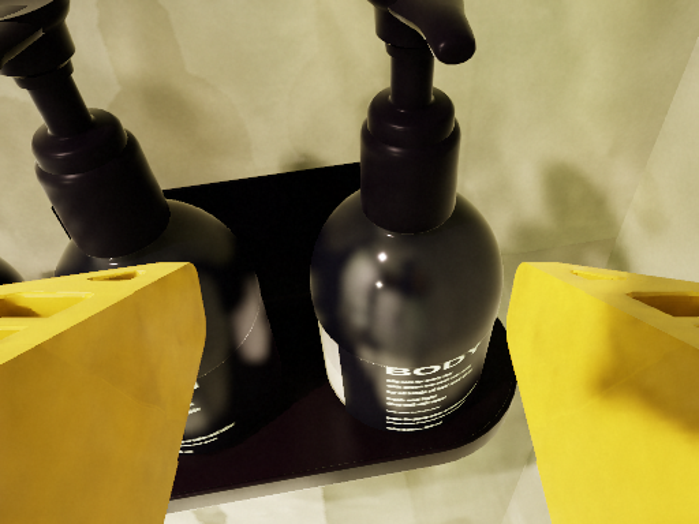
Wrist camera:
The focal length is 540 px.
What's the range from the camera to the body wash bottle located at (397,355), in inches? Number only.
6.6

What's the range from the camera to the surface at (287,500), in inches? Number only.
17.7

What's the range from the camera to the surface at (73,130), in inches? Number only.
5.3

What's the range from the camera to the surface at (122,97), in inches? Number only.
7.3

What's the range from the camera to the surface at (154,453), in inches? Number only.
2.7

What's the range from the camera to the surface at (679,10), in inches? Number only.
7.7

